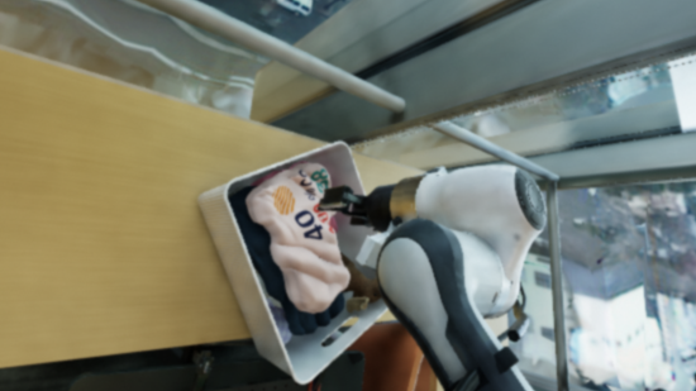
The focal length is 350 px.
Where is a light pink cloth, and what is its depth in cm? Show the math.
Pixel: (309, 253)
Endpoints: (279, 173), (336, 294)
Span in the image = √((336 − 279)² + (294 − 173)²) = 134 px
True span ≈ 25.4 cm
Depth = focal length × true span / span in the image = 350 × 25.4 / 134 = 66.3 cm
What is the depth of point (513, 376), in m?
0.271
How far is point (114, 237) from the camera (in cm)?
59.2
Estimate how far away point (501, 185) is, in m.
0.374
